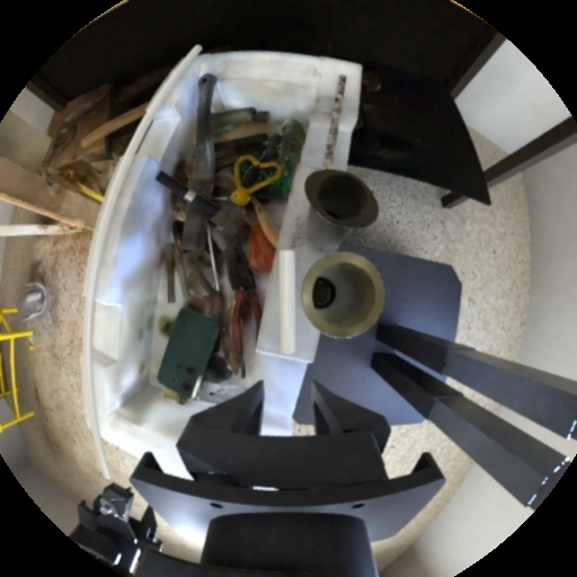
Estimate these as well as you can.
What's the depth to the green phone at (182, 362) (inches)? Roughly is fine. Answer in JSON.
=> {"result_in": 14}
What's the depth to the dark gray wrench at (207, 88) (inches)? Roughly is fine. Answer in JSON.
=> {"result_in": 11}
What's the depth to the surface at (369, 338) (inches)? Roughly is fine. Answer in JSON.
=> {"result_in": 27}
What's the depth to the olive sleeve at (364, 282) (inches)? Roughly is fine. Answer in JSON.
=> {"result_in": 6}
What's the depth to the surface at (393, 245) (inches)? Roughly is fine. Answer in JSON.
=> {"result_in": 36}
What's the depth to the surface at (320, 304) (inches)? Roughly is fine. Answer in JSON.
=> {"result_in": 10}
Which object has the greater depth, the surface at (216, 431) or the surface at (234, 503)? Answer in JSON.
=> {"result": "surface at (216, 431)"}
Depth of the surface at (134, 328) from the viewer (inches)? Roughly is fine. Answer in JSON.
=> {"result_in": 13}
